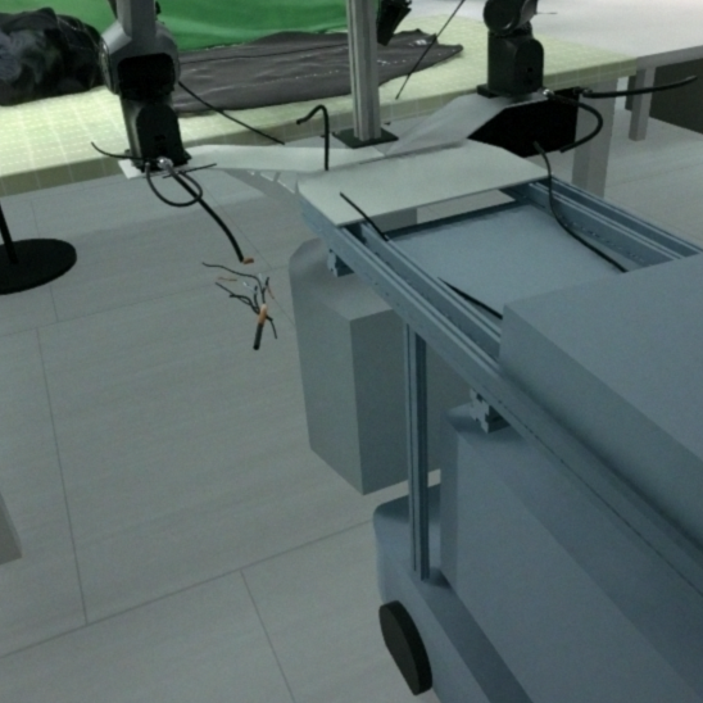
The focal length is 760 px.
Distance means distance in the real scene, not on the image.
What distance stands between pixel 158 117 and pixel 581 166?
3.117ft

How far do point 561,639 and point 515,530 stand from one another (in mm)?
117

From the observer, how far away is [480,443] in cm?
87.5

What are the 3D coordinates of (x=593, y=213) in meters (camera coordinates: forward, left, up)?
(0.887, -0.282, 0.161)

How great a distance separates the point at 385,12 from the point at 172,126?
1.435ft

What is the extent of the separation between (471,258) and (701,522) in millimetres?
461

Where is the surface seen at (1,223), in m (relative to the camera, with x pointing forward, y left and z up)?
(2.479, 1.141, 0.417)

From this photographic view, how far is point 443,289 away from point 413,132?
472 mm

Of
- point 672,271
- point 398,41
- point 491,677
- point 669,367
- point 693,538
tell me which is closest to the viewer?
point 693,538

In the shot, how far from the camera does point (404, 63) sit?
4.795 ft

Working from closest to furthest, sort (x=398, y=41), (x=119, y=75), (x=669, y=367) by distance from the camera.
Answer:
(x=669, y=367) < (x=119, y=75) < (x=398, y=41)

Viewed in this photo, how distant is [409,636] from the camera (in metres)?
1.126

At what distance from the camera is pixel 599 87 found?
1.504 meters

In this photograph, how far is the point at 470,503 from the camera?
0.917 meters

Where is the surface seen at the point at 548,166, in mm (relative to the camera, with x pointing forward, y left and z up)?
(946, -245, 231)

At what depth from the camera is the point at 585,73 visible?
4.525 ft

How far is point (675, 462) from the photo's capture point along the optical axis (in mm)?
467

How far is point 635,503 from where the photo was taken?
19.48 inches

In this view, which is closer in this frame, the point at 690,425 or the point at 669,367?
the point at 690,425

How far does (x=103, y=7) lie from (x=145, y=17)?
794 millimetres

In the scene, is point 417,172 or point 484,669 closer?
point 484,669

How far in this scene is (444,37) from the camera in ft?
5.515

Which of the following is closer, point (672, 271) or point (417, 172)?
point (672, 271)
